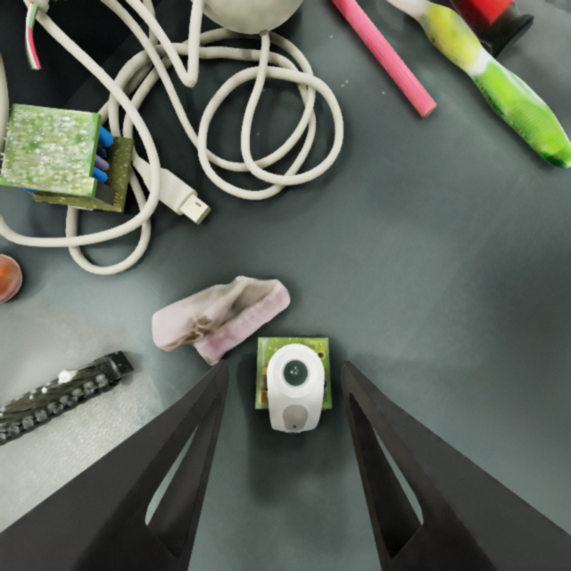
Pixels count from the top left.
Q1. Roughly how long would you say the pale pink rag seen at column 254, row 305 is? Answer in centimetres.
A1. About 6.8 centimetres

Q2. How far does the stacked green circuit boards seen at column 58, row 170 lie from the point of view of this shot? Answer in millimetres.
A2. About 98 millimetres

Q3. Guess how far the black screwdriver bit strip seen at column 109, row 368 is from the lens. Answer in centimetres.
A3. About 10.8 centimetres

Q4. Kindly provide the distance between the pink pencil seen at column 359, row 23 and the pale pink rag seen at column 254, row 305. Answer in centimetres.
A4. About 18.6 centimetres

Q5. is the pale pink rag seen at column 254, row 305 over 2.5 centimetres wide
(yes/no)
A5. Yes

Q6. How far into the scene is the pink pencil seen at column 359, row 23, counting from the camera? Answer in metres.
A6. About 0.125 metres

